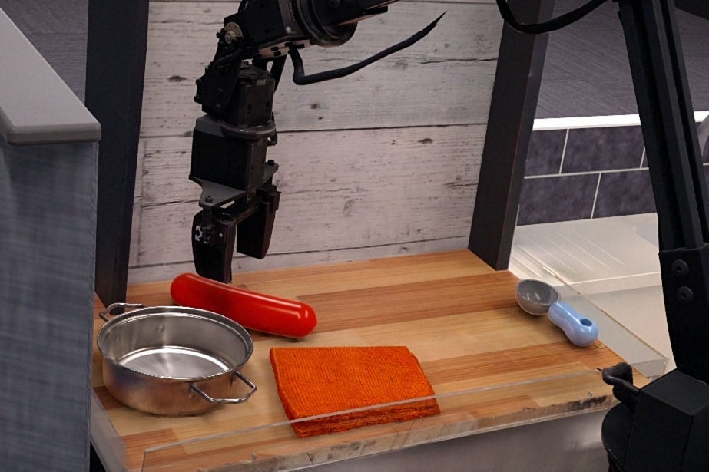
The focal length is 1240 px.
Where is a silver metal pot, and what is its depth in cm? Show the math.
Position in the image: (197, 371)
Endpoints: (103, 356), (244, 365)
Apparent size = √((244 − 103)² + (365 − 356)²) = 141 px
True size ≈ 8.9 cm
Distance = focal length × true size / apparent size = 1240 × 8.9 / 141 = 78.3 cm
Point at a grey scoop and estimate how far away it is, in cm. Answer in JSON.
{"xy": [541, 294], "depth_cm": 100.8}
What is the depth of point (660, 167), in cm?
62.4
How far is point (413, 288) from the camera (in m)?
1.014
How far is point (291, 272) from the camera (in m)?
1.014
